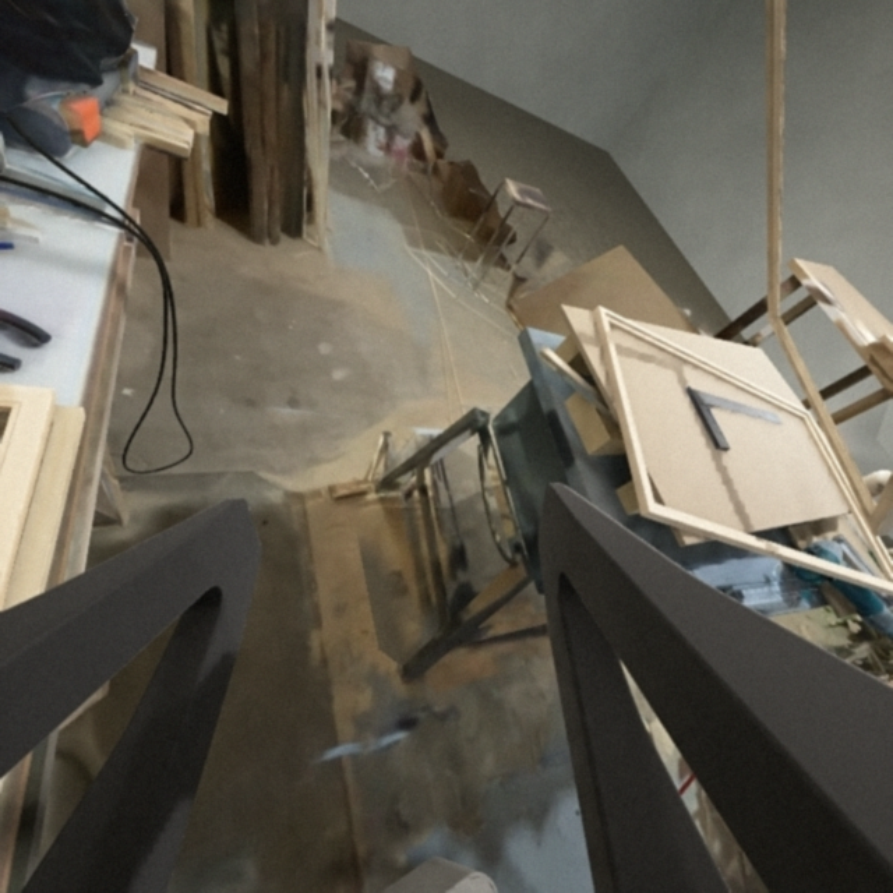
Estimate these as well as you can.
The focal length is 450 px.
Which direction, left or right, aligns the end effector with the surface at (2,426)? left
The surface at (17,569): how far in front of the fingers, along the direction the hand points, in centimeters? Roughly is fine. ~15 cm
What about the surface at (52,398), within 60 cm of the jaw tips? yes
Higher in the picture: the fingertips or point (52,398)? point (52,398)
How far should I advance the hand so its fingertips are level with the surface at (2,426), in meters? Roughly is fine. ~0.25 m
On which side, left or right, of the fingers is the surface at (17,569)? left
